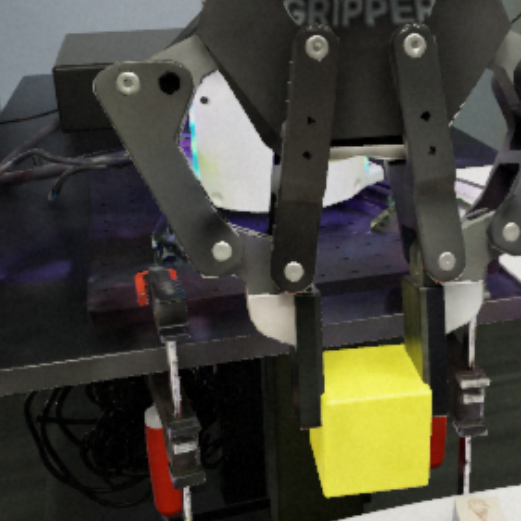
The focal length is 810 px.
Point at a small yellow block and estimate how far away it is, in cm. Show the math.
Location: (364, 384)
Edges: (365, 348), (377, 490)
Apparent span = sqrt((377 - 365)^2 + (490 - 348)^2) = 143 px
Actual span: about 4.1 cm
Distance = focal length * actual span / apparent span = 810 * 4.1 / 143 = 23.2 cm
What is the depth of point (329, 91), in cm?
20.4
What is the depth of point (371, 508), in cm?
165.2
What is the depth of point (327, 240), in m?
0.661
